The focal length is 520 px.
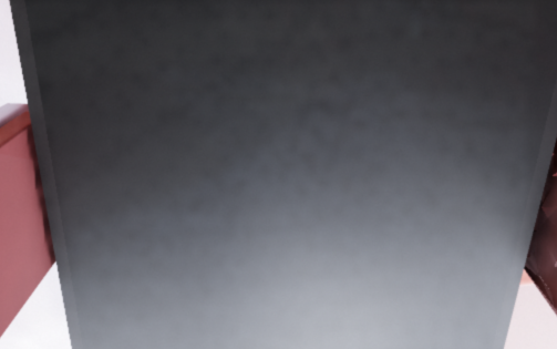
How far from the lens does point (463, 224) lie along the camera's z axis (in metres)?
0.070

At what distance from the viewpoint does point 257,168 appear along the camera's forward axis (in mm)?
67

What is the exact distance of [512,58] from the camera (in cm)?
6.1

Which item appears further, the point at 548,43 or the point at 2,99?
the point at 2,99

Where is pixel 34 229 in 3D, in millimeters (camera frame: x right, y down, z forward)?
(-32, 7, 69)

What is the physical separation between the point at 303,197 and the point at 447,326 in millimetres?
30

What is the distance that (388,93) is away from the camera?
0.206 feet

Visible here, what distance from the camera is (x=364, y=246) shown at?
0.071 meters

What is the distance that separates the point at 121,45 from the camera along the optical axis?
6.1 cm

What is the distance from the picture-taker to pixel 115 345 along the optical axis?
0.259ft

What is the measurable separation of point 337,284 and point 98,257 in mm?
34

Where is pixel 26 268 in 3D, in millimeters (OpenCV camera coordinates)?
(-33, 12, 67)

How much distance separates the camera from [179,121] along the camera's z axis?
0.211ft

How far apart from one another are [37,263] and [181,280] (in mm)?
19

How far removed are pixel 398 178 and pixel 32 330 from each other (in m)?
0.174

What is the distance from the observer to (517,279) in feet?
0.241

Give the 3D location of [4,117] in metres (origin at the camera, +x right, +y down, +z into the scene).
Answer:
(-0.035, -0.007, 0.067)

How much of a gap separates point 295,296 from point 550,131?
0.132ft

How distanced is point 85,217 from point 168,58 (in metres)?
0.025

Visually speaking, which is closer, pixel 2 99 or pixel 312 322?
pixel 312 322
